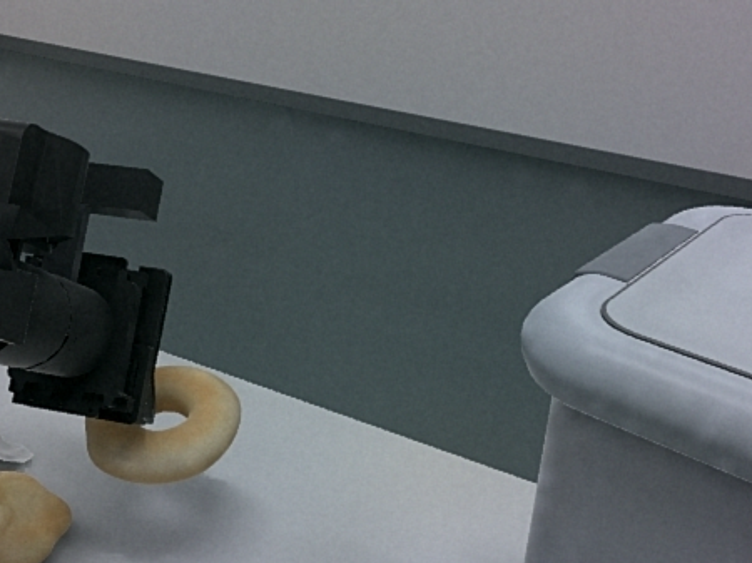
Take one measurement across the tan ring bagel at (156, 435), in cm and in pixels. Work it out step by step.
Real size ≈ 10.5 cm
Edge pixels: (106, 472), (228, 385)
Size in pixels = √((228 - 106)² + (472 - 385)²) = 150 px
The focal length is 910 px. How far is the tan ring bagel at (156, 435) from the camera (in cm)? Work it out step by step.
Distance = focal length × real size / size in pixels = 910 × 10.5 / 150 = 63.7 cm
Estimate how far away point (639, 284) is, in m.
0.334
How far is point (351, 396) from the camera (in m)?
2.321
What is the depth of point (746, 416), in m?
0.267
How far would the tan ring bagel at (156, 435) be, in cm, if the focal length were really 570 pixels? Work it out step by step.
Distance = focal length × real size / size in pixels = 570 × 10.5 / 150 = 39.9 cm
